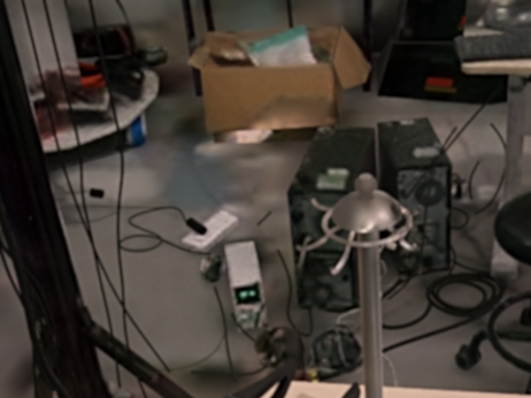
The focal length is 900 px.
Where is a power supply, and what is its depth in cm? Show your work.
Position in the image: (253, 289)
Opposite edges: (239, 242), (254, 330)
Apparent size = sqrt((254 - 239)^2 + (330 - 242)^2) = 89 px
Real size ≈ 24.5 cm
Distance = focal length * real size / apparent size = 900 * 24.5 / 89 = 247.8 cm
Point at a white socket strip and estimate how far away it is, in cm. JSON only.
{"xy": [218, 231], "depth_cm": 272.6}
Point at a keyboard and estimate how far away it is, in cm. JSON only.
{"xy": [500, 50], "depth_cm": 206.5}
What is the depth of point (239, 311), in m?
2.31
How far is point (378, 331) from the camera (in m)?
0.82
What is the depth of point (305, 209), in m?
2.23
